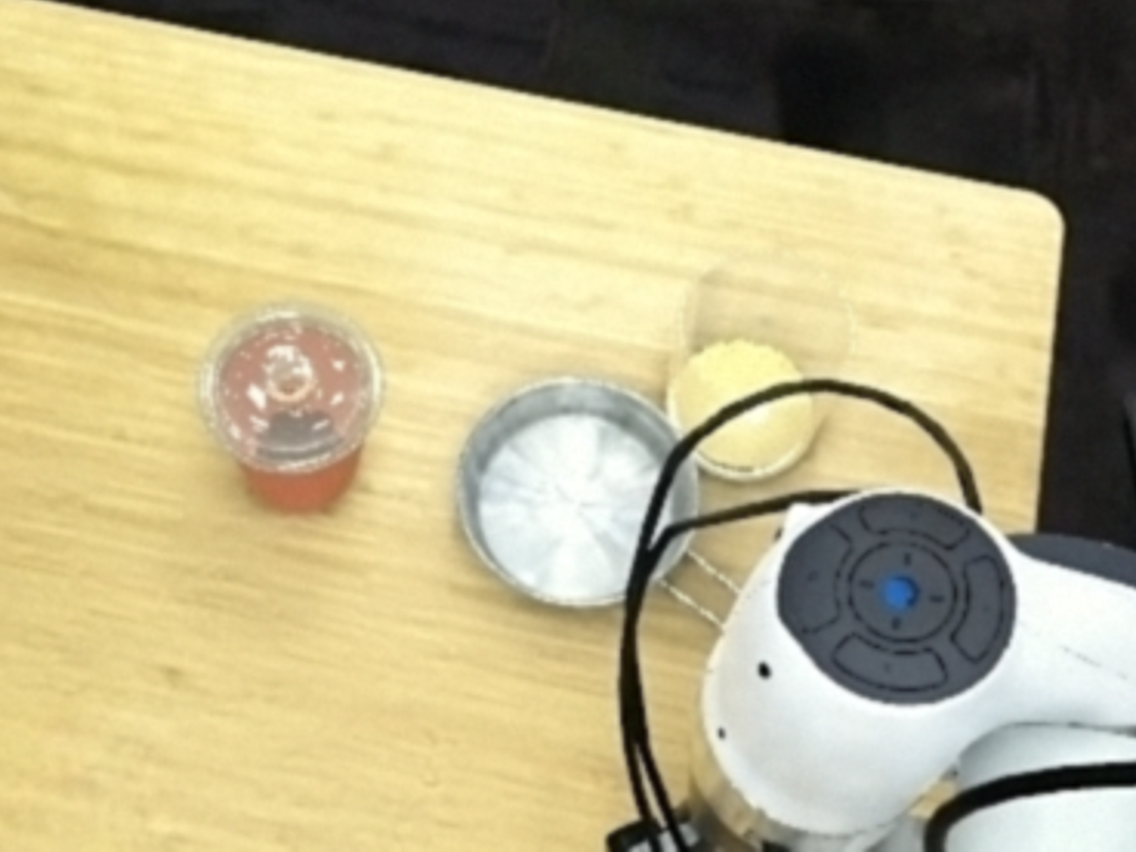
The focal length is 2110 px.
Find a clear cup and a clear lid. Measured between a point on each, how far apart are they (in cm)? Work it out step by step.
Clear cup: at (720, 304), depth: about 106.0 cm
Clear lid: at (263, 409), depth: about 100.0 cm
Offset across the image: about 23.0 cm
Depth offset = 106.0 - 100.0 = 6.0 cm
Total distance = sqrt(offset across the image^2 + depth offset^2) = sqrt(23.0^2 + 6.0^2) = 23.8 cm
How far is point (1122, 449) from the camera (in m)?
1.113
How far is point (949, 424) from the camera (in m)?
1.090
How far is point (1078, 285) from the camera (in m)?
1.965
